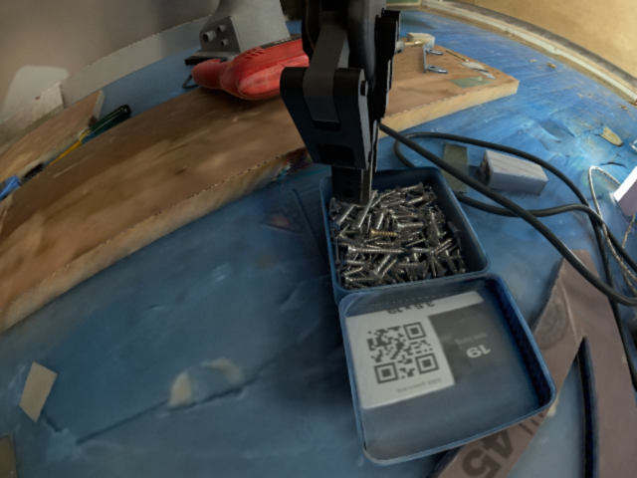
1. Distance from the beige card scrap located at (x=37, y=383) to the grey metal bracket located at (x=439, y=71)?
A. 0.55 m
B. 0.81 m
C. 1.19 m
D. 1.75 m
A
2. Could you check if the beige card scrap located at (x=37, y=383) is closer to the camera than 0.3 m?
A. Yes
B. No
A
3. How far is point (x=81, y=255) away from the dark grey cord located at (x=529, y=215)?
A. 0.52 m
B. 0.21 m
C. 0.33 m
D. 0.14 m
C
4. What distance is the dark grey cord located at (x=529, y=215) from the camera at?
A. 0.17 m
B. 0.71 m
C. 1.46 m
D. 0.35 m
A
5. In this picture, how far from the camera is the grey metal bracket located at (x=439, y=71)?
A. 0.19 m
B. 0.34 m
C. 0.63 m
B
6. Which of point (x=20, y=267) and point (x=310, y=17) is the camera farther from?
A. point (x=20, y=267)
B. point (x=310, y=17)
A
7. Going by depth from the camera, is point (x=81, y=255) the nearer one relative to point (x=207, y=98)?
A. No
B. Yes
B
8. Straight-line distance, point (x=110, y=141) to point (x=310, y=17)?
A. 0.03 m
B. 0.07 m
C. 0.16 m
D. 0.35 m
D
